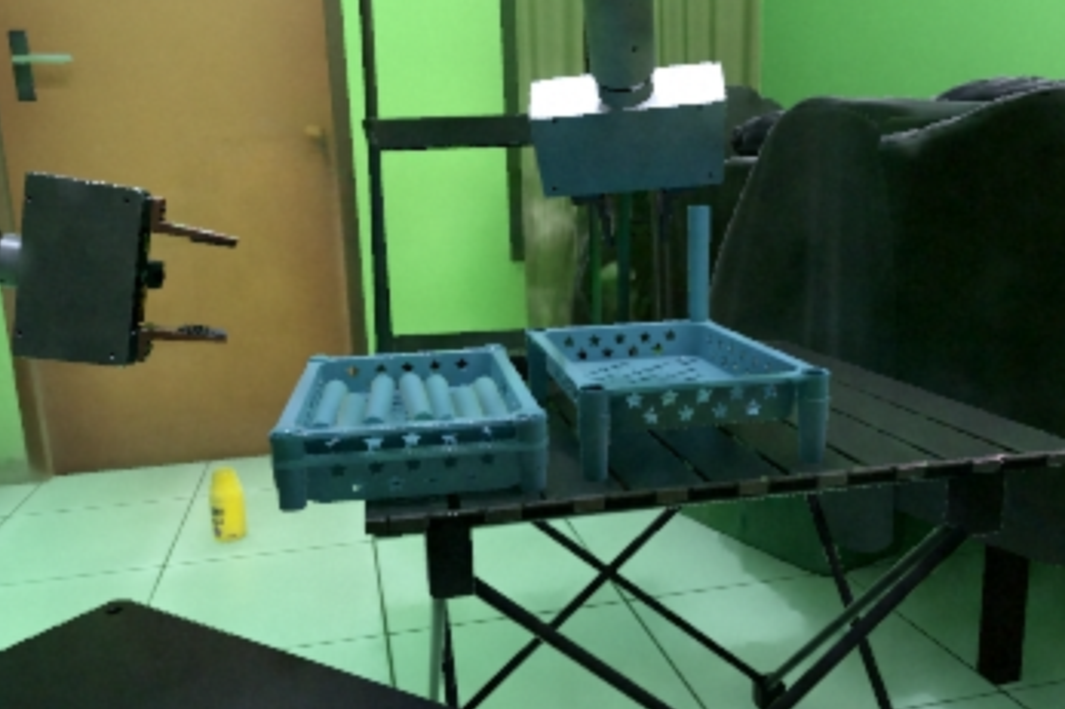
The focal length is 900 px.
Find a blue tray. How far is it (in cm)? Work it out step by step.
Location: (323, 489)
Opposite edges: (276, 485), (545, 461)
Apparent span = sqrt((545 - 276)^2 + (485 - 461)^2) = 270 px
Actual span ≈ 18.1 cm
Depth = focal length * actual span / apparent span = 900 * 18.1 / 270 = 60.3 cm
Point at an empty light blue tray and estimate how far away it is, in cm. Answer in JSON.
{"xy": [618, 394], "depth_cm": 63.3}
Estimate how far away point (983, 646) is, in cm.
124.2
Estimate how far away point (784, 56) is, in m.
2.350
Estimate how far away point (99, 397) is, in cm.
230.2
